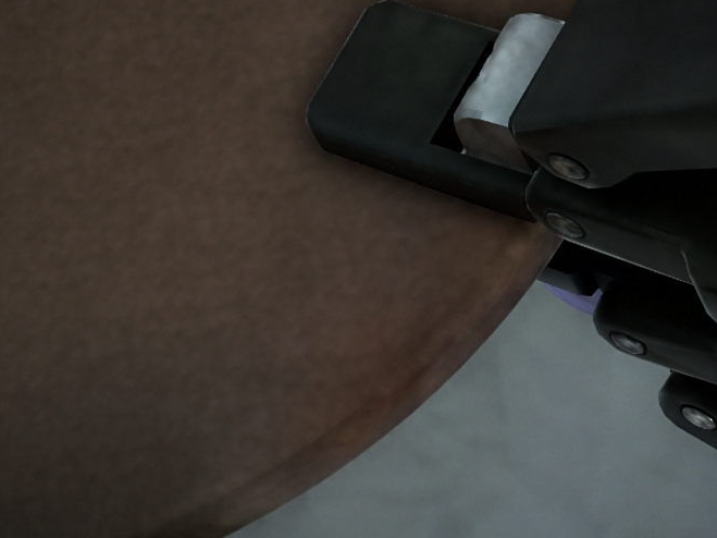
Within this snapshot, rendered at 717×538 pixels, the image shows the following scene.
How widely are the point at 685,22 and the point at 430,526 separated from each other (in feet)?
0.50

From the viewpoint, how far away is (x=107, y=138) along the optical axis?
0.55 m

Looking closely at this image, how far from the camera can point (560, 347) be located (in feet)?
2.03

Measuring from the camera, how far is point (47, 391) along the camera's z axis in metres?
0.53

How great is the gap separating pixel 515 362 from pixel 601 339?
14mm

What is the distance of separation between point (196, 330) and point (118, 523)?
2.9cm

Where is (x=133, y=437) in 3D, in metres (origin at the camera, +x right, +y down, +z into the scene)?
(-0.029, 0.022, 0.526)

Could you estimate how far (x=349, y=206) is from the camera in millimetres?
534

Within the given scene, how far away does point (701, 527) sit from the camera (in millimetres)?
608

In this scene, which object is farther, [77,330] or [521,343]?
[521,343]

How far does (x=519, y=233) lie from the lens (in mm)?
524

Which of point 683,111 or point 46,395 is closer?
point 683,111

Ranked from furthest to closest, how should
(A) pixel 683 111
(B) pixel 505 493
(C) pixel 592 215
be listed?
1. (B) pixel 505 493
2. (C) pixel 592 215
3. (A) pixel 683 111

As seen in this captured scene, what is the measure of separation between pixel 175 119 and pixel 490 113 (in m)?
0.06

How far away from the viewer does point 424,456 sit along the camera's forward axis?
613 mm

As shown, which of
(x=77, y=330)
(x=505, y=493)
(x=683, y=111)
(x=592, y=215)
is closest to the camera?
(x=683, y=111)

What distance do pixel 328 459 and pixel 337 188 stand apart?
0.04 meters

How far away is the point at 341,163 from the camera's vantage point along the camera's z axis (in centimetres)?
53.8

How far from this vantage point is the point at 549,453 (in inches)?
24.14

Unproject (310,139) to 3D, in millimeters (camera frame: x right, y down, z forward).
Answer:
(-6, -17, 541)

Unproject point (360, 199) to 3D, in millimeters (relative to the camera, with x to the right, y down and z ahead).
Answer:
(0, -9, 534)

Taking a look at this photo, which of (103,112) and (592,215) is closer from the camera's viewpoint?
(592,215)
